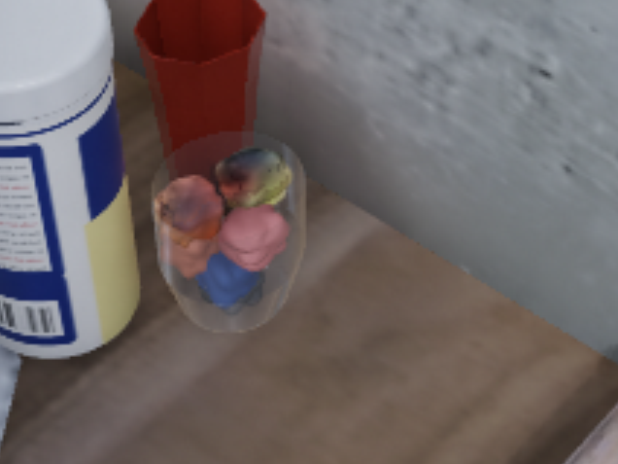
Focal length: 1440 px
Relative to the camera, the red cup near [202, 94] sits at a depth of 84.7 centimeters.
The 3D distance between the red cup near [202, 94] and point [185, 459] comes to 21.2 centimeters.
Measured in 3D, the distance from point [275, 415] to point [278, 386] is 2.1 centimeters.
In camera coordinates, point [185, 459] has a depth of 81.8 centimeters.
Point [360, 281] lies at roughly 90.7 centimeters from the camera.
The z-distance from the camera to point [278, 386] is 85.2 centimeters.
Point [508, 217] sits 86.8 centimeters from the camera.
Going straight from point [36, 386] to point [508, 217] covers 29.8 centimeters.
